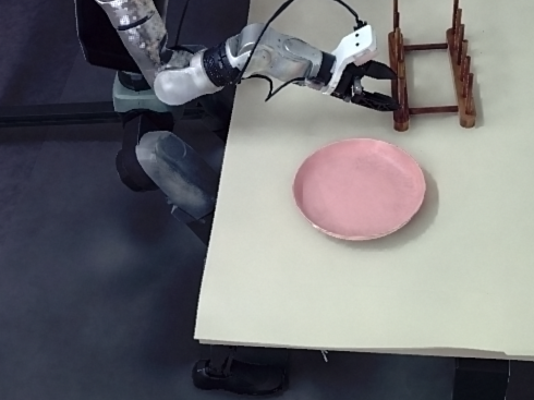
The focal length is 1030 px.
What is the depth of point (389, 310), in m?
1.37
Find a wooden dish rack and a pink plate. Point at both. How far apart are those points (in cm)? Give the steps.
Wooden dish rack: pixel (463, 79), depth: about 156.7 cm
Pink plate: pixel (327, 185), depth: about 151.8 cm
Difference in the image plane: about 26.7 cm
Depth difference = 156.7 - 151.8 = 4.9 cm
Distance = sqrt(difference in the image plane^2 + depth difference^2) = sqrt(26.7^2 + 4.9^2) = 27.1 cm
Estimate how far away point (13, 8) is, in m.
3.15
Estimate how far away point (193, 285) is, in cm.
241.3
